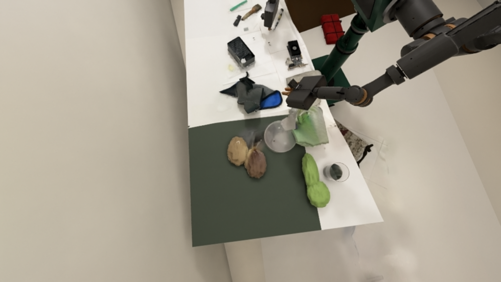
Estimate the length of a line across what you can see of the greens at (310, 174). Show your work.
Physical span ≈ 23.6 cm
Opposite edges: (303, 157), (324, 206)
Span in pixels = √((324 − 303)² + (206 − 157)²) = 53 px
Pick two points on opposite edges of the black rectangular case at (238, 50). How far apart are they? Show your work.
Physical span ≈ 18.0 cm
Opposite edges: (231, 40), (250, 65)
Span in pixels = √((250 − 231)² + (65 − 40)²) = 31 px
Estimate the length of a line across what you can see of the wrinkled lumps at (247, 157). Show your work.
Physical span ≈ 22.5 cm
Opposite edges: (228, 144), (265, 171)
Span in pixels = √((265 − 228)² + (171 − 144)²) = 46 px
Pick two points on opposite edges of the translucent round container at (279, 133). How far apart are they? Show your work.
Physical span ≈ 15.6 cm
Opposite edges: (271, 122), (285, 151)
Span in pixels = √((285 − 271)² + (151 − 122)²) = 32 px
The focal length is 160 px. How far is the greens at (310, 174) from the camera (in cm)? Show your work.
Distance = focal length × physical span / span in pixels = 160 × 23.6 / 53 = 71.2 cm
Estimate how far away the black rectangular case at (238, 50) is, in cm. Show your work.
Distance = focal length × physical span / span in pixels = 160 × 18.0 / 31 = 92.9 cm
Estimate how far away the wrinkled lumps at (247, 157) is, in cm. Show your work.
Distance = focal length × physical span / span in pixels = 160 × 22.5 / 46 = 78.3 cm
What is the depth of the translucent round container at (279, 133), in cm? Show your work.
Distance = focal length × physical span / span in pixels = 160 × 15.6 / 32 = 78.0 cm
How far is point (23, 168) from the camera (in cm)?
29.1
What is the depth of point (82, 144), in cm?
40.9
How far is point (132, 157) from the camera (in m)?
0.579
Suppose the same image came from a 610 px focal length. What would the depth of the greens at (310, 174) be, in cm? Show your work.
Distance = focal length × physical span / span in pixels = 610 × 23.6 / 53 = 271.6 cm
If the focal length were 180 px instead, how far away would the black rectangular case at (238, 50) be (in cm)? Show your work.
Distance = focal length × physical span / span in pixels = 180 × 18.0 / 31 = 104.5 cm
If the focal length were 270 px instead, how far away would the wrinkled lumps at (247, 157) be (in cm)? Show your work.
Distance = focal length × physical span / span in pixels = 270 × 22.5 / 46 = 132.1 cm
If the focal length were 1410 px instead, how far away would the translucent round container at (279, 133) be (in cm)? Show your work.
Distance = focal length × physical span / span in pixels = 1410 × 15.6 / 32 = 687.4 cm
